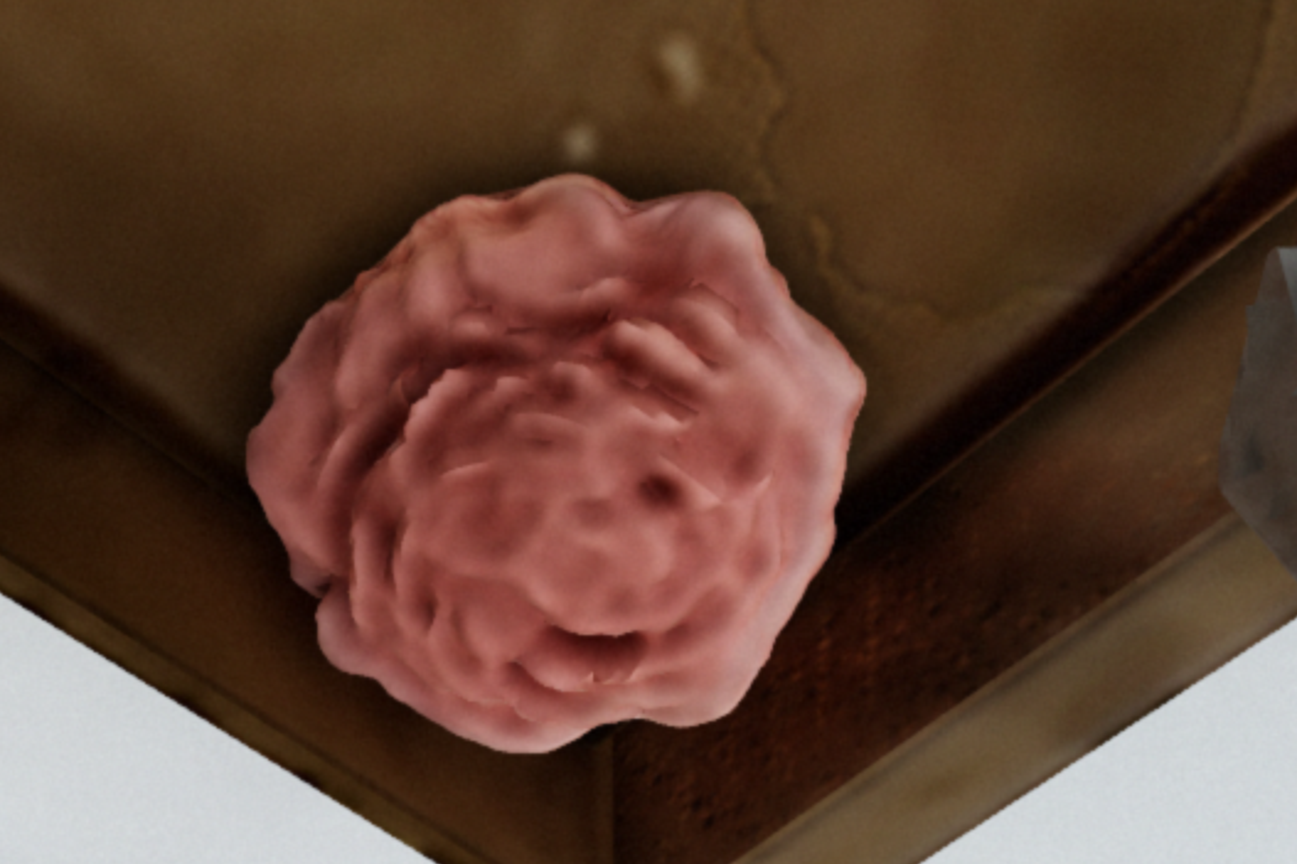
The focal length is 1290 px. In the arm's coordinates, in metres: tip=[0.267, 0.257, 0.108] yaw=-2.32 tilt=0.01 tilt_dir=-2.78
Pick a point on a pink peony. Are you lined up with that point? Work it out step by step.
Pink peony: at (655, 468)
Spot straight below the gripper: (596, 141)
Offset right in the picture ≈ 0.004 m
Offset up in the picture ≈ -0.021 m
Picture right, in the arm's axes = (cos(yaw), sin(yaw)) = (cos(-2.32), sin(-2.32)) = (-0.681, -0.732)
Picture up, in the arm's axes = (-sin(yaw), cos(yaw)) = (0.732, -0.681)
Move = offset right × picture right + offset up × picture up = 0.004 × (-0.681, -0.732) + (-0.021) × (0.732, -0.681) = (-0.018, 0.011) m
New position = tip + move = (0.267, 0.257) + (-0.018, 0.011) = (0.249, 0.268) m
Length of the move = √((-0.018)² + 0.011²) = 0.021 m
Lined up (within 0.02 m)? 0.021 ≥ 0.02, so no
